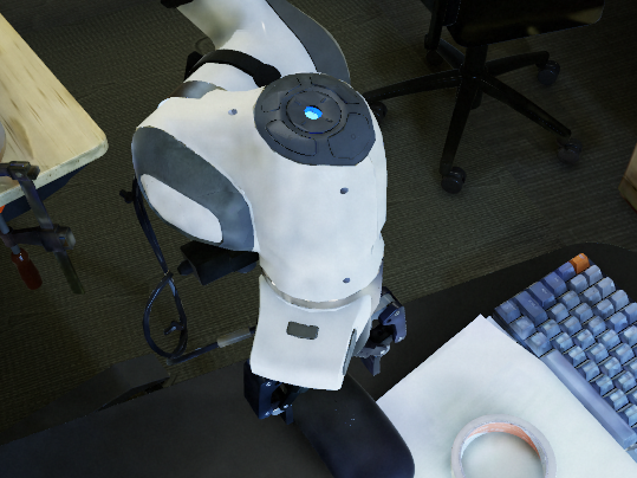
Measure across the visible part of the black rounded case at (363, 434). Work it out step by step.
Real size: about 7.6 cm
Endpoints: (323, 463), (388, 417)
Size in pixels = sqrt((388 - 323)^2 + (463 - 417)^2) = 80 px
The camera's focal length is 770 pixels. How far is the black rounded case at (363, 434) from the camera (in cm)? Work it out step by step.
Distance from the camera = focal length * real size / size in pixels = 770 * 7.6 / 80 = 73.2 cm
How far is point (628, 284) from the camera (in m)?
0.87
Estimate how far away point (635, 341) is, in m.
0.78
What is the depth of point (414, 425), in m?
0.78
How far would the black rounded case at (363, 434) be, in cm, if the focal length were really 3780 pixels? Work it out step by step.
Distance from the camera = focal length * real size / size in pixels = 3780 * 7.6 / 80 = 359.1 cm
